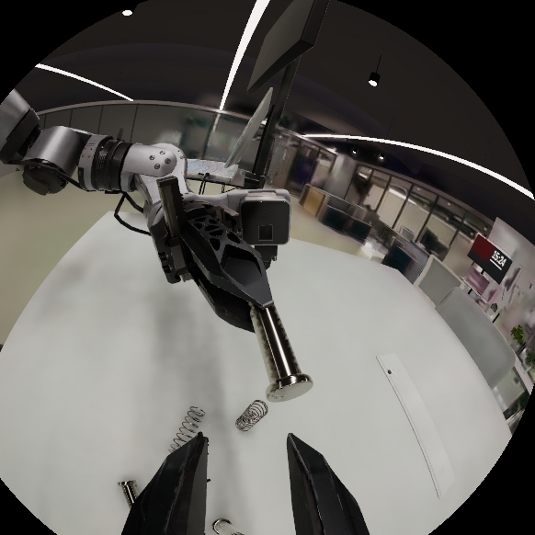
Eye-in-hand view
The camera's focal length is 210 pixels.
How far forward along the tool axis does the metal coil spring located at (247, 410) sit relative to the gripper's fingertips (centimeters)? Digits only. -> 7.3
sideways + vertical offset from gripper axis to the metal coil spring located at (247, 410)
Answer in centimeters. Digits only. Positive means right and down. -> +0.3, +4.7
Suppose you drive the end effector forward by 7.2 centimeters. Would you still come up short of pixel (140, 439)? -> no
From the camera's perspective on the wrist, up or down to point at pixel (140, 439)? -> down
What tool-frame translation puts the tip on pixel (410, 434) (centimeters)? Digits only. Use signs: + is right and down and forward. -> +24.7, +16.5, +8.9
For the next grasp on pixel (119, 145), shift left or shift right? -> left
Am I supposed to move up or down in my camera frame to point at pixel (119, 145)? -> up
